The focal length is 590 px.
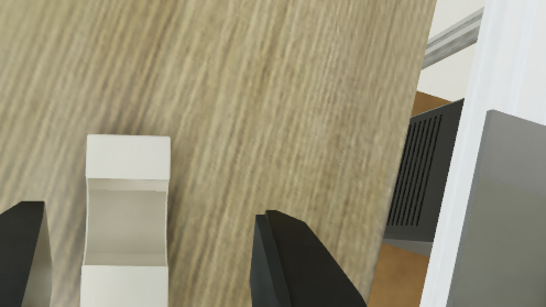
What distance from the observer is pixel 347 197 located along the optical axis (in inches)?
9.90

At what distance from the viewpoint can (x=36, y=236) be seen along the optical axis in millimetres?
125

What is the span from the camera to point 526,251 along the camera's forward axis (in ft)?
0.87

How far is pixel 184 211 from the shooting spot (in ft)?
0.77

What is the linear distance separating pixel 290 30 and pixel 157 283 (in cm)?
12.1

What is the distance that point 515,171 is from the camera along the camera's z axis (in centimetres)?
27.0

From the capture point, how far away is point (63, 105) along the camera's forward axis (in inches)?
8.93

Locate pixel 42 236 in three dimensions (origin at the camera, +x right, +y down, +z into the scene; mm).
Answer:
(-53, 19, 130)

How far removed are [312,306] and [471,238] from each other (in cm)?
16.0

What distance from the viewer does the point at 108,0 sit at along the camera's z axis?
236mm

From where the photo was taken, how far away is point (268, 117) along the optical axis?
0.811 feet

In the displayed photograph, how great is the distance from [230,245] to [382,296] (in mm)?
629

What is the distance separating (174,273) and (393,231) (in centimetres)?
53.5

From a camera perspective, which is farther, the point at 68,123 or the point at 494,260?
the point at 494,260

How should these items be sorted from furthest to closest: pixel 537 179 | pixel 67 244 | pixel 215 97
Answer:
pixel 537 179, pixel 215 97, pixel 67 244

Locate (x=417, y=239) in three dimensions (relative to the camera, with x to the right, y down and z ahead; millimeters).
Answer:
(151, 91, 682)
